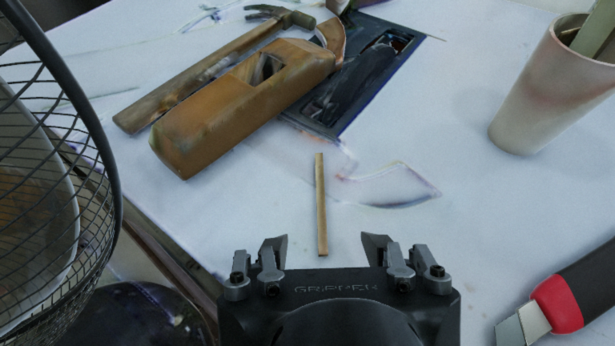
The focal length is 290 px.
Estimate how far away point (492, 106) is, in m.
0.352
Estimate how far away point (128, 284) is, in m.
0.420
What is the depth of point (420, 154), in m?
0.317
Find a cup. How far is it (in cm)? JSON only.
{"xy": [558, 74], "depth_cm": 23.3}
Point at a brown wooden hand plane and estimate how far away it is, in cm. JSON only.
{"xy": [184, 142], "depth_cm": 27.4}
